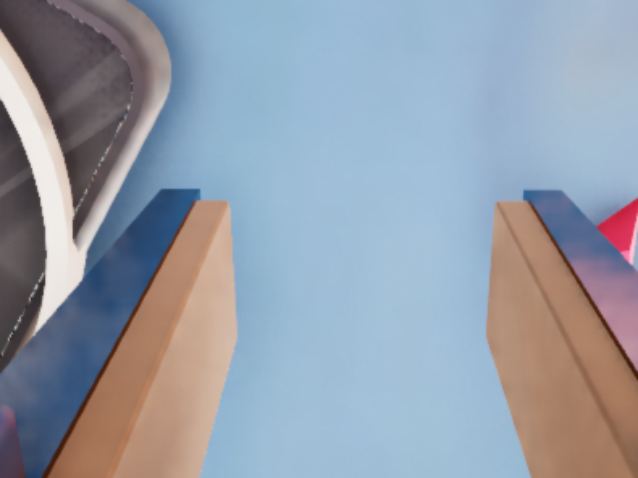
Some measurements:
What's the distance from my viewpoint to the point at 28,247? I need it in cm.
11.3 cm
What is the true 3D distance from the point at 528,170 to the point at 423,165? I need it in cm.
1.5 cm
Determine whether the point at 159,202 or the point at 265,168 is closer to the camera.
The point at 159,202
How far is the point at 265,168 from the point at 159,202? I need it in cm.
4.3 cm
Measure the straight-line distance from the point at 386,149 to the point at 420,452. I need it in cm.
5.2 cm
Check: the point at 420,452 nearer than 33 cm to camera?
Yes
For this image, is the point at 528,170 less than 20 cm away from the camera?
Yes
